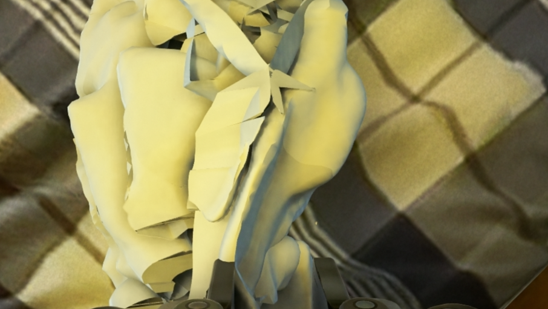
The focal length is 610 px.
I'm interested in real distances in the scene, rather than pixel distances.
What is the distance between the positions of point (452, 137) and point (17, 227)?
16.01 inches

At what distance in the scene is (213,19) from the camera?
19.9 centimetres

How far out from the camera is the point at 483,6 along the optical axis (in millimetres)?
564

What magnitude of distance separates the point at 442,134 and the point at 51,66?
0.362m

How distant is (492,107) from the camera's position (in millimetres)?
566

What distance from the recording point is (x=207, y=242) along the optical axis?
184 millimetres

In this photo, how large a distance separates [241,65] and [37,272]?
43.9 centimetres

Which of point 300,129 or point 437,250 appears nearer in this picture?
point 300,129

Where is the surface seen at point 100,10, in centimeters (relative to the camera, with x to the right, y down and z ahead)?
(-7.9, -6.5, 27.7)

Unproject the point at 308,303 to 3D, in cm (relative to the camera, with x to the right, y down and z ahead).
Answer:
(1.3, 5.8, 23.8)

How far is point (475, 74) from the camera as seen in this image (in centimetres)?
56.4

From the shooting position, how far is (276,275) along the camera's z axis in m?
0.214

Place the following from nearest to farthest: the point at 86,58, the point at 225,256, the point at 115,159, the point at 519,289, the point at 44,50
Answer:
the point at 225,256, the point at 115,159, the point at 86,58, the point at 44,50, the point at 519,289

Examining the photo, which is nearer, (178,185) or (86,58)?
(178,185)

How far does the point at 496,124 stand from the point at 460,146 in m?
0.039

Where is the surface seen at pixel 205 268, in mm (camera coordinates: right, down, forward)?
(-21, 34, 183)

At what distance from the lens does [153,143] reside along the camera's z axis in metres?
0.208

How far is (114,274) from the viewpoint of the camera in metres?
0.264

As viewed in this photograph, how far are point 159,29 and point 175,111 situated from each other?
0.042 meters

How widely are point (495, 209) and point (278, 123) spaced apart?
433 mm

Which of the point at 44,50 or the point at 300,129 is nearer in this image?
the point at 300,129

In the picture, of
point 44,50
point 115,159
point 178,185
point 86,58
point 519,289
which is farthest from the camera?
point 519,289

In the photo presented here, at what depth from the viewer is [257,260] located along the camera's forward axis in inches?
7.99
